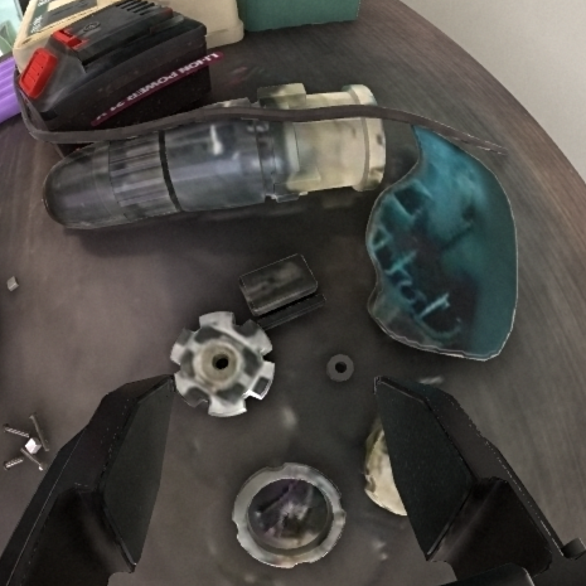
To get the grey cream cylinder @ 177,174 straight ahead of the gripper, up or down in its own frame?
Up
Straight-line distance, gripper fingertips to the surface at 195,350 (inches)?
2 in
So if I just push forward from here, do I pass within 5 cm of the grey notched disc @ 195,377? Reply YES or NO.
YES
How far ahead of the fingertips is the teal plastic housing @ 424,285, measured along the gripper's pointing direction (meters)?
0.05 m
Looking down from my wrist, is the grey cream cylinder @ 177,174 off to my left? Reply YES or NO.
YES
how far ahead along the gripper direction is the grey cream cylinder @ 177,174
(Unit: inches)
2 in
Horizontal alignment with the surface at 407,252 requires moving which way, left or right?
Right
